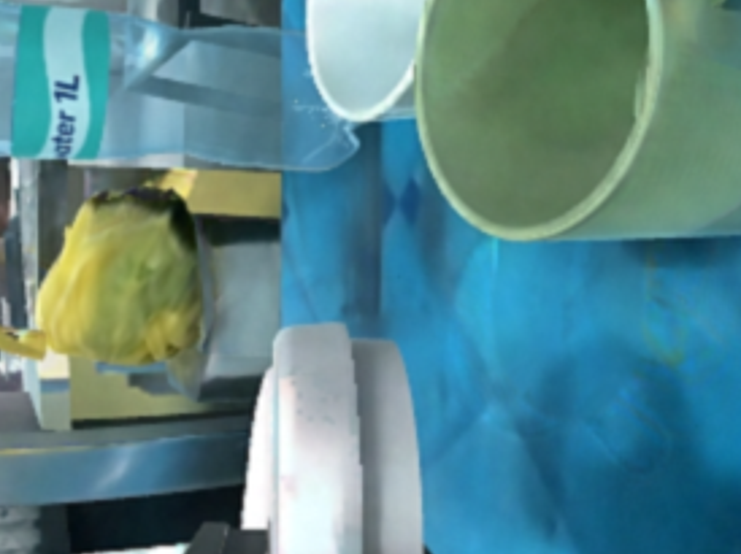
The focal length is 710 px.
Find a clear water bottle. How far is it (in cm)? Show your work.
Position in the image: (133, 90)
Edge pixels: (117, 159), (123, 14)
Size in the image = √((123 − 117)² + (159 − 14)²) = 145 px
Actual size ≈ 7.1 cm
Depth = focal length × actual size ÷ size in the image = 710 × 7.1 ÷ 145 = 34.8 cm
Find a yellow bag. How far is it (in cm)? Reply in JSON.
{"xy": [133, 282], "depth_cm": 58.6}
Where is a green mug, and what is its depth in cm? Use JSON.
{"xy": [642, 128], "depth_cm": 11.6}
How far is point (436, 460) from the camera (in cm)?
32.4
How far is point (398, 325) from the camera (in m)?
0.361
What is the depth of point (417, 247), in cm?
34.8
